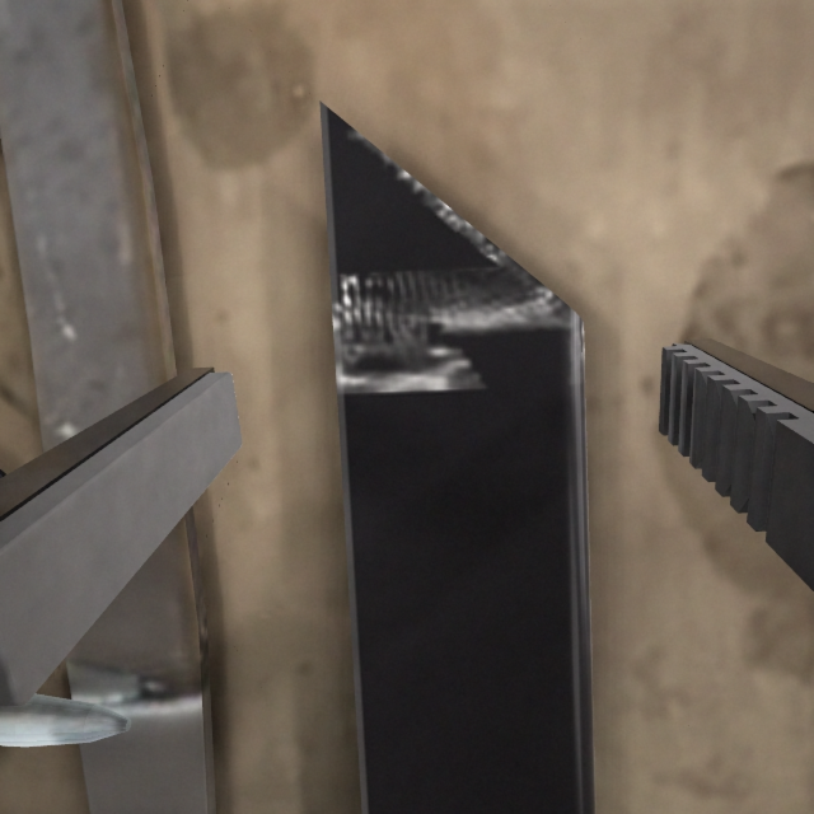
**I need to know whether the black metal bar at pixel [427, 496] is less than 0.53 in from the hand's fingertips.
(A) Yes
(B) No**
B

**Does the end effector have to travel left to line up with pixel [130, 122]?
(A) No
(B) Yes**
B

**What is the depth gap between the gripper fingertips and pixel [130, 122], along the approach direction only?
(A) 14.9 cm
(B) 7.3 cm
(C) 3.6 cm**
C

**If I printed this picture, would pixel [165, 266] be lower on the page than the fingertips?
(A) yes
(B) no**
B

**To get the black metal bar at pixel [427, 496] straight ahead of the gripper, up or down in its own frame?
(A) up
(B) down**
B

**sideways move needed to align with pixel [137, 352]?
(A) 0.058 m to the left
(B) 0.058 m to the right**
A

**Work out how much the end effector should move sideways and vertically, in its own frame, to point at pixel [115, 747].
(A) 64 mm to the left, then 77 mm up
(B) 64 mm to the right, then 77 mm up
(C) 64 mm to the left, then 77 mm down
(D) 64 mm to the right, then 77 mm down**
C

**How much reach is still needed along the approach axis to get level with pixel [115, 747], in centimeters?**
1.3 cm

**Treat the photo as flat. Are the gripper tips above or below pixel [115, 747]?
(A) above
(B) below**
A

